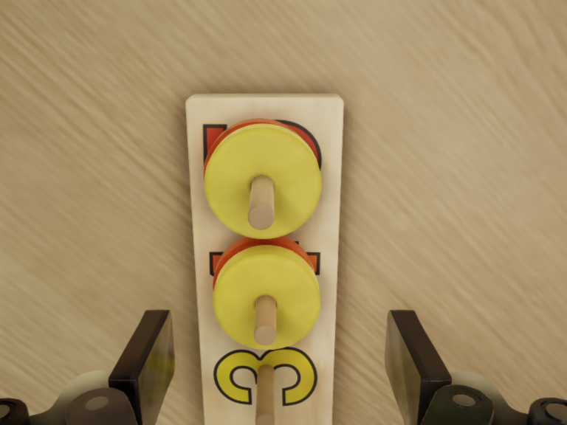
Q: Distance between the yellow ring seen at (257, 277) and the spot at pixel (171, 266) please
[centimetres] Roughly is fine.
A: Around 5 cm.
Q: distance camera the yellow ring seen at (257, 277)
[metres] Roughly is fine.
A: Around 0.18 m.
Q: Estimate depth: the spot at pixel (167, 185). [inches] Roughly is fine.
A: Around 8 in.
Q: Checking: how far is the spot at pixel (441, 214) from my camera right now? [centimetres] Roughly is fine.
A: Around 21 cm.
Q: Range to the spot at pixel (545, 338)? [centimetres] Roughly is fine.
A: Around 22 cm.
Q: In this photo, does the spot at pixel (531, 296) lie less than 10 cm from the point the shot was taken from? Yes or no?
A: No.
